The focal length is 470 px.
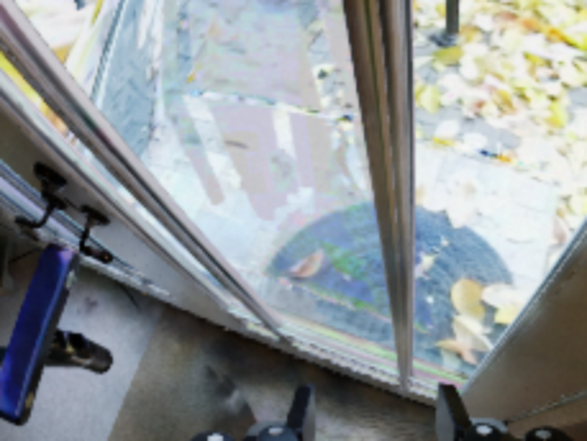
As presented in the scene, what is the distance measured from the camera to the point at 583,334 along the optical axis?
379mm

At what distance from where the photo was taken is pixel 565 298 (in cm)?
33.6

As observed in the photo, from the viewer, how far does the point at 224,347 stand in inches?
62.92

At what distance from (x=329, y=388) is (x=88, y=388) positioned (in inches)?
37.54

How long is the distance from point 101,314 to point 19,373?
1.538 meters

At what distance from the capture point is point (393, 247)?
1.330 ft

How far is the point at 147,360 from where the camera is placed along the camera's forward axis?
5.399 feet

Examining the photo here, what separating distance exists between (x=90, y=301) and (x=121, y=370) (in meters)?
0.347

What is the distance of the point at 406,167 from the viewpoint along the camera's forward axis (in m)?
0.305

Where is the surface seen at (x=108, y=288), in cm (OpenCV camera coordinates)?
(-76.2, 25.5, 183.5)

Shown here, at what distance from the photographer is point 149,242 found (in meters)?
0.879

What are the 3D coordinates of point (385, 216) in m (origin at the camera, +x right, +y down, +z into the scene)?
(0.071, -0.003, 0.361)

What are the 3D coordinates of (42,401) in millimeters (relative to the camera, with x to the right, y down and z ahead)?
(-1066, 693, 1676)

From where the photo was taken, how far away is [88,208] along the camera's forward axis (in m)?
0.792

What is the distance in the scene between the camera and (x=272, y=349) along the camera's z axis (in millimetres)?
1553
